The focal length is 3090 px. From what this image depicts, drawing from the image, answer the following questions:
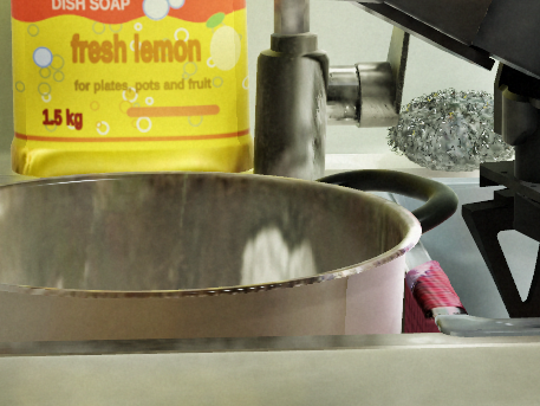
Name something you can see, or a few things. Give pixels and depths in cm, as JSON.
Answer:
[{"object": "tap", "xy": [383, 87], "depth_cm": 192.6}, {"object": "pink checked rag", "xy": [433, 297], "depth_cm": 161.7}]

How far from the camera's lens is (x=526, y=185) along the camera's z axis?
1.737 m

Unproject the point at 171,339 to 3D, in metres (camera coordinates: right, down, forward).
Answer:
(-0.050, 0.069, 1.564)

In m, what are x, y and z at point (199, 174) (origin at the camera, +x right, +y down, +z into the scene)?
(-0.042, -0.017, 1.844)

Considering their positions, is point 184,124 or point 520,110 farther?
point 184,124

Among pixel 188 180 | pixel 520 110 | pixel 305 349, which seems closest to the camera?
pixel 305 349

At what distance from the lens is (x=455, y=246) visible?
191.2cm

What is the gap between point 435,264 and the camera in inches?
66.63

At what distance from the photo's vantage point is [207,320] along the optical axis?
1578 mm

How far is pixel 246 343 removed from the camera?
5.101ft

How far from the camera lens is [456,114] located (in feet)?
6.415

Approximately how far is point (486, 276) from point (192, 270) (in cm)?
19.1

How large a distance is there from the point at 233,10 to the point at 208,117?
0.070m

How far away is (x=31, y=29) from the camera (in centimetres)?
192.7

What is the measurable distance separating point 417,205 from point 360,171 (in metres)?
0.083

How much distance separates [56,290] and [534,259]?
1.449 feet

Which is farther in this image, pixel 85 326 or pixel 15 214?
pixel 15 214

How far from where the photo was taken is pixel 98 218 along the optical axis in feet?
6.048
